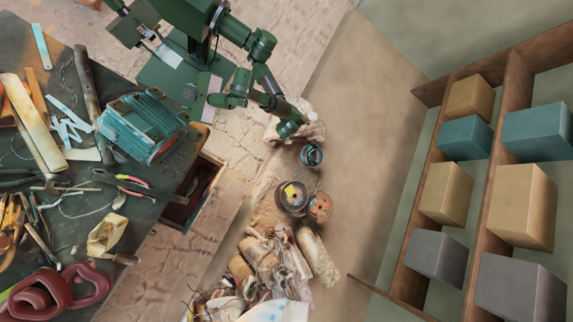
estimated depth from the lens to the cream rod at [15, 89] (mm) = 759
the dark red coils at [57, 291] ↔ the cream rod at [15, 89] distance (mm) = 649
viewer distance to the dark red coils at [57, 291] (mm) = 747
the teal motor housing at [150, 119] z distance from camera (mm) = 769
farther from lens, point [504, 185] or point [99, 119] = point [504, 185]
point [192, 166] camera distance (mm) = 1197
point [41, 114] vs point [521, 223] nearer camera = point [41, 114]
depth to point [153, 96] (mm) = 822
